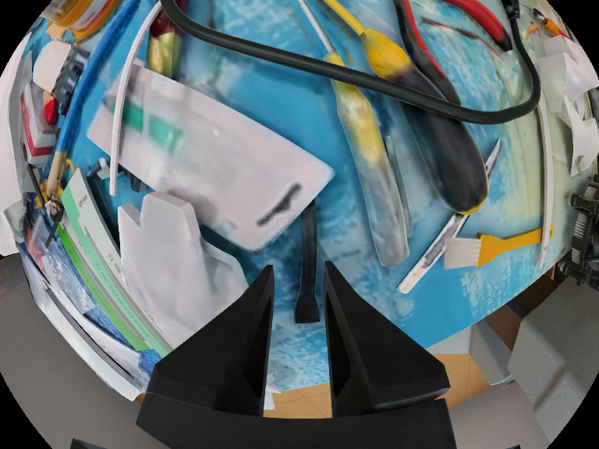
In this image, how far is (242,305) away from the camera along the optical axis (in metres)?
0.072

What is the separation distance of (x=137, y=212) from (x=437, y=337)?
223mm

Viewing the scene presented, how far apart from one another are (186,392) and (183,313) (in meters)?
0.081

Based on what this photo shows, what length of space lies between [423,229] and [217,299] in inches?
4.73

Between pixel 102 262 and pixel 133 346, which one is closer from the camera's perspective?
pixel 102 262

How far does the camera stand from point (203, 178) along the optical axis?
0.327 ft

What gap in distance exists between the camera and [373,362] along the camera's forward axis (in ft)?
0.142

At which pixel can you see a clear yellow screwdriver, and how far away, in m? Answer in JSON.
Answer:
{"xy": [366, 153], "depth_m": 0.095}

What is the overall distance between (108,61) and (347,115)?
163 millimetres

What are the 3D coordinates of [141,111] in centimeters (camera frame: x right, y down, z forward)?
(-8.1, -5.8, 8.9)

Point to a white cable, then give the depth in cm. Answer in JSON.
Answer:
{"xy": [124, 77], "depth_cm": 7.6}

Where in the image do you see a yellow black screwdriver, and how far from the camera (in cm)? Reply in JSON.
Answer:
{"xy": [443, 161], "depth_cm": 8.6}

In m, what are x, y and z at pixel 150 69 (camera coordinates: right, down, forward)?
(-0.080, -0.083, 0.085)

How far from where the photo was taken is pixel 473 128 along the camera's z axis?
10.2 cm

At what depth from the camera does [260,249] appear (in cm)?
11.0

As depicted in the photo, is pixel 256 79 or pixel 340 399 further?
pixel 256 79

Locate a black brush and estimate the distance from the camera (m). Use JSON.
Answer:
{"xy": [307, 302], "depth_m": 0.127}

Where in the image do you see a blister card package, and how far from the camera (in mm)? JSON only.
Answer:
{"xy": [187, 150], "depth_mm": 96}

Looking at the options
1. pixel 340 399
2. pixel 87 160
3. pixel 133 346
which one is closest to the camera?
pixel 340 399

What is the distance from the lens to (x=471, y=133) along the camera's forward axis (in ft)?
0.337

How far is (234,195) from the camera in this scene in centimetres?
10.2

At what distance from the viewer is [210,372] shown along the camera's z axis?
0.139 feet
